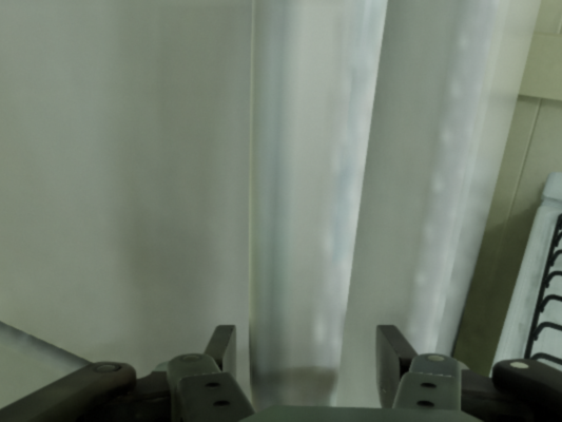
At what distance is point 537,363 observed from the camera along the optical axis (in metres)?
0.125

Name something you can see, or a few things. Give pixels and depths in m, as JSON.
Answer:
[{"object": "stove grate", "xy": [546, 274], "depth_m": 0.770}]

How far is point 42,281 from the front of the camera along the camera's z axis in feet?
0.936

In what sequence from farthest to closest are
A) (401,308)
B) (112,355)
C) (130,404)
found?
(112,355), (401,308), (130,404)

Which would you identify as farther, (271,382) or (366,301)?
(366,301)

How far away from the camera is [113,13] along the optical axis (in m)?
0.174

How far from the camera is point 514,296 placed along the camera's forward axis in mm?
744

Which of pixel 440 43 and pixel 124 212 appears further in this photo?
pixel 124 212

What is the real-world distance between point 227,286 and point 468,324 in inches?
43.13

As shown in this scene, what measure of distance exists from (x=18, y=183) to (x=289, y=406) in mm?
240

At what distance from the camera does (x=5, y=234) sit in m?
0.278

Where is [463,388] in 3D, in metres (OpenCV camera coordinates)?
(0.044, 0.043, 0.124)

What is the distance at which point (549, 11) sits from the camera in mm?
820

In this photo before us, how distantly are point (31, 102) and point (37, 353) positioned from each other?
192mm

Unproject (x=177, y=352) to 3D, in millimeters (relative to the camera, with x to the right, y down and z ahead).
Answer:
(-52, 71, 260)

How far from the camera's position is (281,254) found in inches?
5.11

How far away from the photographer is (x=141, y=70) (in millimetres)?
181
